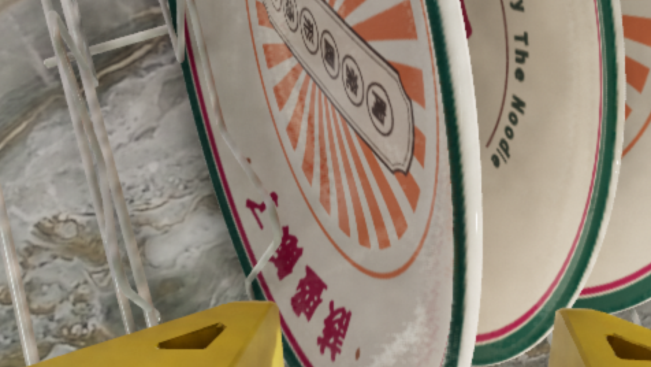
### Advance the TCP 200 millimetres along its approach direction: would it remain short of the wire dish rack at (78, 106)?
no

### Advance the TCP 70 millimetres along its approach direction: would it remain short of pixel (86, 212)?
yes

